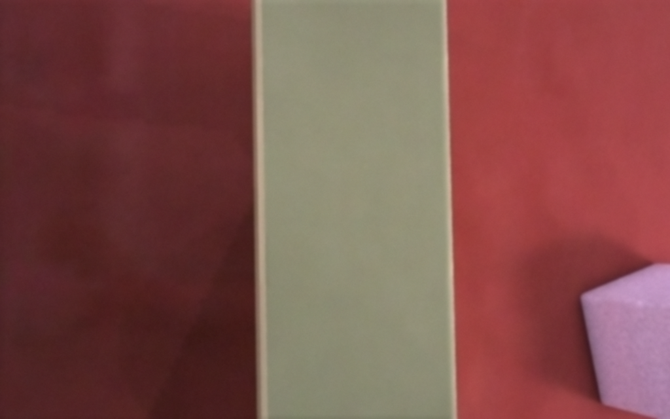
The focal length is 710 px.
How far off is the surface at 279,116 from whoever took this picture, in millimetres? 74
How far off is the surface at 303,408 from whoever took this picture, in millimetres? 73
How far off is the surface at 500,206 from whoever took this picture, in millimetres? 332
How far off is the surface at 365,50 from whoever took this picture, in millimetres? 74
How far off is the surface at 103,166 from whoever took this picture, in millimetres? 248
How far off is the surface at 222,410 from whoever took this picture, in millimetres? 266
